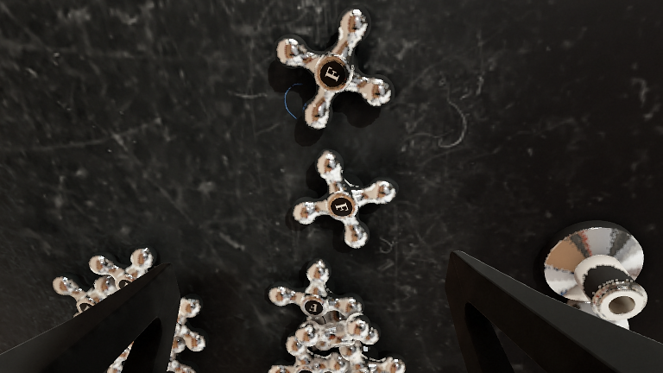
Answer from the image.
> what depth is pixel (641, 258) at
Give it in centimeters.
~24.1cm
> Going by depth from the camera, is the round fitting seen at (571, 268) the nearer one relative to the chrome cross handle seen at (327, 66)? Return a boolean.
False
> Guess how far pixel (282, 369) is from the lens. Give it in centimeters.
~30.8cm
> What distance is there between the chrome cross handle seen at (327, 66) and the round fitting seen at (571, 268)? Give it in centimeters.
~19.0cm
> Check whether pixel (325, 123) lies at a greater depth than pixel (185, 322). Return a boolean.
False
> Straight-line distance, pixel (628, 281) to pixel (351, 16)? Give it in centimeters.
~20.1cm
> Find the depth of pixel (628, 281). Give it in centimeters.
~21.4cm
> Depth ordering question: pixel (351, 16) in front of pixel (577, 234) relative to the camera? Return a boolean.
True
